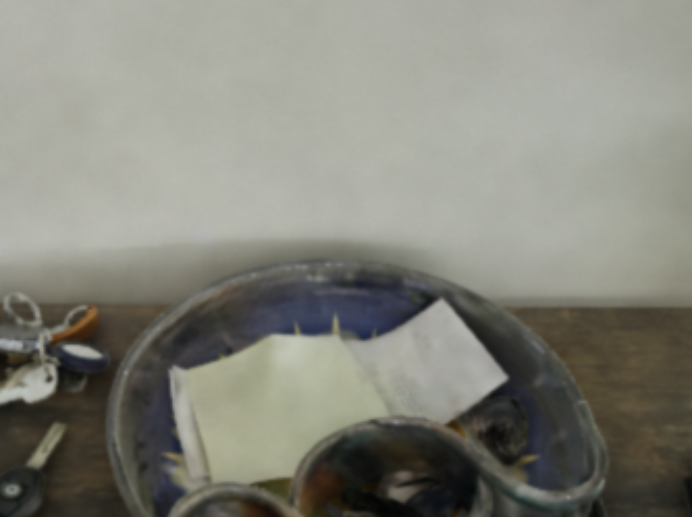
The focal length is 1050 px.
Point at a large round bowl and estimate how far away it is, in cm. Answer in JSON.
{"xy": [562, 472], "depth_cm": 59.2}
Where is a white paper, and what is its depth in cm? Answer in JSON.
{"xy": [402, 360], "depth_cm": 66.5}
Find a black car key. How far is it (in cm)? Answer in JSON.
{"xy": [3, 509], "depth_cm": 57.8}
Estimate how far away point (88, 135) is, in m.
0.671
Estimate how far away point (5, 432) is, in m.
0.642
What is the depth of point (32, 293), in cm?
75.0
